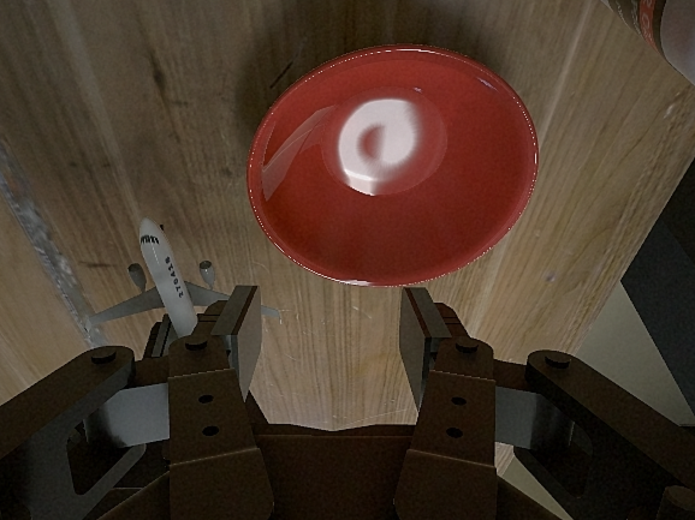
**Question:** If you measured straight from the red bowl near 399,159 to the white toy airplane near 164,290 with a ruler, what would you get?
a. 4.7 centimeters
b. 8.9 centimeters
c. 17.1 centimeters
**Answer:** c.

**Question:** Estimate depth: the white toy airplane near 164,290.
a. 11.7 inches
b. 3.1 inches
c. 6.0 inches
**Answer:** a.

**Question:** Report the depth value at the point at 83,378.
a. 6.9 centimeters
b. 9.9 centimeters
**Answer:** b.

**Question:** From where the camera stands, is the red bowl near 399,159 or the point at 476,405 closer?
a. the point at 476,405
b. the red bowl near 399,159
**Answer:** a.

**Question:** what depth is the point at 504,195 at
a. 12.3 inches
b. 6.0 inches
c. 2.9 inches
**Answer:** a.

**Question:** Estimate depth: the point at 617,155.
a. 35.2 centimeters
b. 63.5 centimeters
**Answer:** a.

